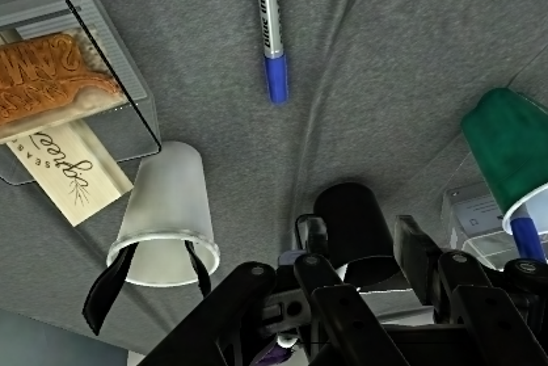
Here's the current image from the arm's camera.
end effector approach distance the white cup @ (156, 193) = 5 inches
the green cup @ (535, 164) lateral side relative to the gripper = Right
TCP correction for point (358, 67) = Right 1 inch / up 3 inches
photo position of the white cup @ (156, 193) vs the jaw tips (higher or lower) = Higher
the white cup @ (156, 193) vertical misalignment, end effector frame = Down 1 inch
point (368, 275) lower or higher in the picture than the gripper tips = Lower
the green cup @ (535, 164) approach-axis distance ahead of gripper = 5 inches
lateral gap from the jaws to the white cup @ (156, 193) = Left 5 inches
